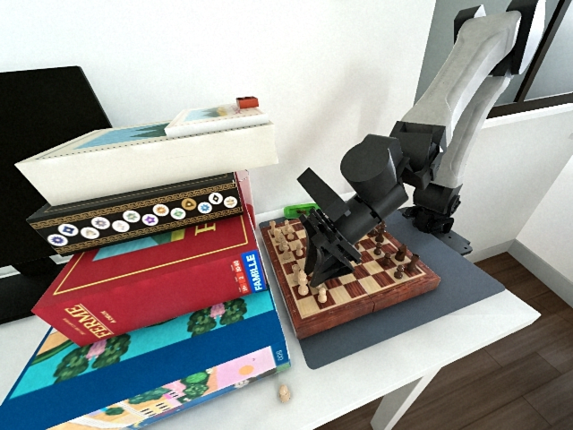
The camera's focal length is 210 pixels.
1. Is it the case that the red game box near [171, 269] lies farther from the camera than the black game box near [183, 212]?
No
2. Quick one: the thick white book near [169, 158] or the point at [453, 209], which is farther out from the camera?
The point at [453, 209]
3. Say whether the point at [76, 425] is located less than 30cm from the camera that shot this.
Yes
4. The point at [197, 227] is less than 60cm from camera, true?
Yes
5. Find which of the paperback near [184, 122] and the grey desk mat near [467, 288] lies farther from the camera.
The grey desk mat
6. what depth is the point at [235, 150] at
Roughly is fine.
23cm
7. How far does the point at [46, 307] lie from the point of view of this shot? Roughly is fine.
17cm
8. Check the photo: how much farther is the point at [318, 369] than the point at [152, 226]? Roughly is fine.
8cm
